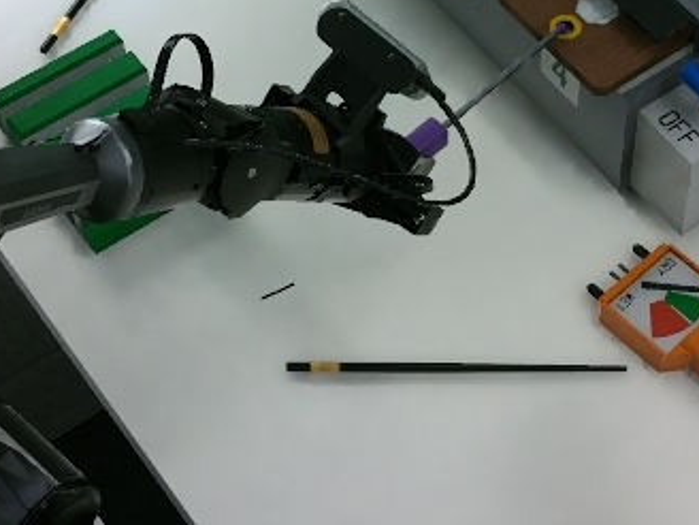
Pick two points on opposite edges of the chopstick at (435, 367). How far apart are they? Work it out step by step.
Physical size ≈ 23.6 cm
Opposite edges: (286, 367), (626, 367)
Size in pixels = 626 − 286 = 340 px
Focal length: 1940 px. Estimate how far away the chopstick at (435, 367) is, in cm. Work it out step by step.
Distance from the camera = focal length × physical size ÷ size in pixels = 1940 × 23.6 ÷ 340 = 134.7 cm
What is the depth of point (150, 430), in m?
1.322
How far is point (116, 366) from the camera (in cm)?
135.3
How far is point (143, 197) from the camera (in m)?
1.033
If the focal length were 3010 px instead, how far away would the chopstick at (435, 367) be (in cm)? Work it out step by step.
Distance from the camera = focal length × physical size ÷ size in pixels = 3010 × 23.6 ÷ 340 = 208.9 cm
